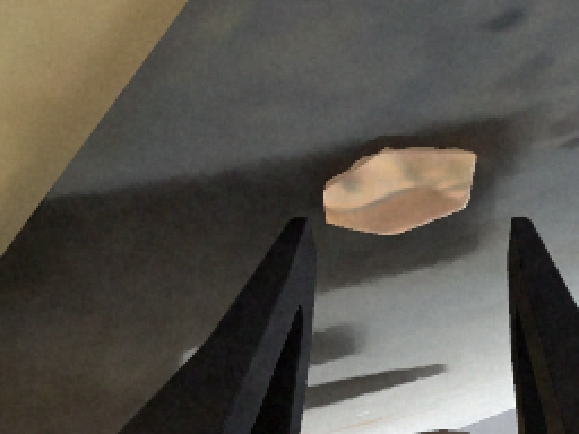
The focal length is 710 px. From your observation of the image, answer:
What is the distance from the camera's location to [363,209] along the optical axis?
128mm

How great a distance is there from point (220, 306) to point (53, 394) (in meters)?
0.07

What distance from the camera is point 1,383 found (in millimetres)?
207

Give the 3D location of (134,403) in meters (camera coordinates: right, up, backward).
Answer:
(-0.049, -0.060, -0.270)

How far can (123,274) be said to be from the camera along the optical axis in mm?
152

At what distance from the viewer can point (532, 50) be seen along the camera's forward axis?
0.321 ft

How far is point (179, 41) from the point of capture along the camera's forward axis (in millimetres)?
84

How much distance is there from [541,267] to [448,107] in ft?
0.10

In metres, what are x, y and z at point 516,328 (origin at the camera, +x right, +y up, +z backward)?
(0.039, -0.019, -0.122)

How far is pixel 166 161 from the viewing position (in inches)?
4.37

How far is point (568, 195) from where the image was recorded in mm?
162

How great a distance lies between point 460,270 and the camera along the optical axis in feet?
0.67
